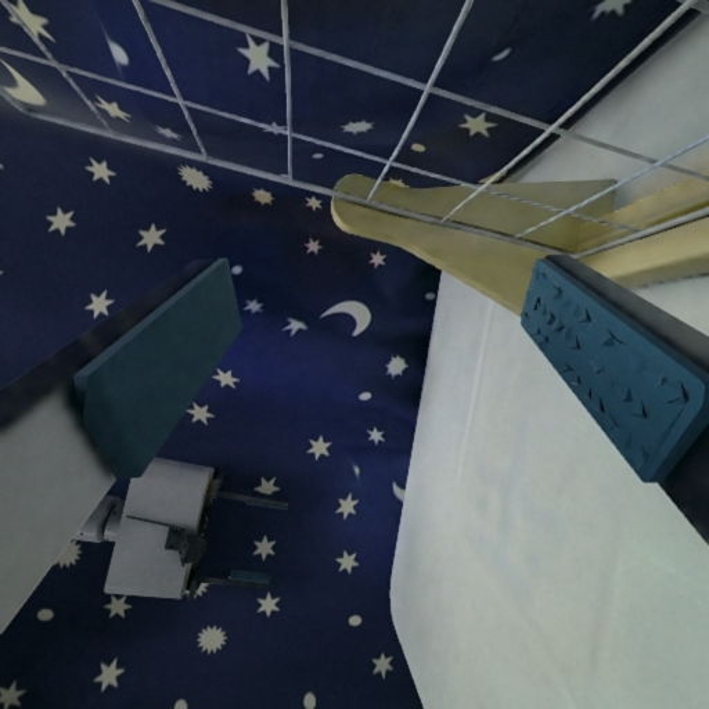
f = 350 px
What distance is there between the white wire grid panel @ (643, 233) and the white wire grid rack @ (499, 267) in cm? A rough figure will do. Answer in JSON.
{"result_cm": 8}
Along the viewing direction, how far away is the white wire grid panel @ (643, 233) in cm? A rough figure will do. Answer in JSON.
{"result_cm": 20}
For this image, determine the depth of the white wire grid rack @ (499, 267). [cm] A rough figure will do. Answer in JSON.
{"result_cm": 24}
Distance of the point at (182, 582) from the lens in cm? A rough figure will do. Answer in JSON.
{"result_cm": 43}
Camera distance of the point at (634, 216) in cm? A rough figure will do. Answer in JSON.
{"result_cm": 21}
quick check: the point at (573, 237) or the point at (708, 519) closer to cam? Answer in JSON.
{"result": "point at (708, 519)"}
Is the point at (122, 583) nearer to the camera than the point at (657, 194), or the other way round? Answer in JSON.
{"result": "point at (657, 194)"}
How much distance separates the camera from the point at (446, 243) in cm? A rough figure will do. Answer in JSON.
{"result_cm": 23}
